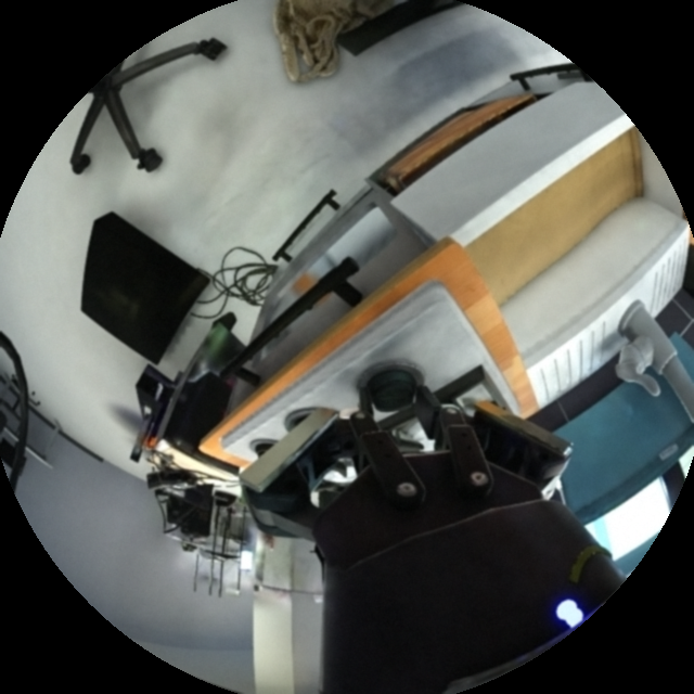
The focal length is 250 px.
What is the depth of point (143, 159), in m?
0.377
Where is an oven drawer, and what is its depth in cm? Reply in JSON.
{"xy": [336, 207], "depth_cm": 45.3}
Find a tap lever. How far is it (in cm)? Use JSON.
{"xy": [628, 371], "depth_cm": 13.0}
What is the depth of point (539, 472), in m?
0.071
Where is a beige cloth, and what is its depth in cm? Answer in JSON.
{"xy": [330, 64], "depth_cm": 31.2}
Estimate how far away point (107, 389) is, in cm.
115.4
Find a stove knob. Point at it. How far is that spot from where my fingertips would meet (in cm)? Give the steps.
Where the fingertips would meet: pixel (392, 397), depth ≈ 16.9 cm
Stove knob: pixel (399, 388), depth ≈ 15.7 cm
Forward = object depth - fingertip depth = 15.7 - 16.9 = -1.2 cm
Right of the fingertips ≈ 0.3 cm
Down from the fingertips ≈ -0.8 cm
Total distance = sqrt(forward^2 + right^2 + down^2) = sqrt((-1.2)^2 + 0.3^2 + (-0.8)^2) = 1.5 cm
